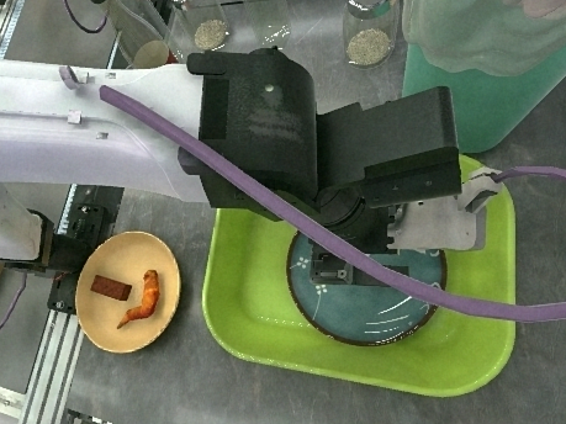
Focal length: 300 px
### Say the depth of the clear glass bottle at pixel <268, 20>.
54.7 cm

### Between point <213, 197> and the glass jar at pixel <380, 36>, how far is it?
43.2 cm

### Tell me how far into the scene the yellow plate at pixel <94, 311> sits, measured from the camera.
49.3 cm

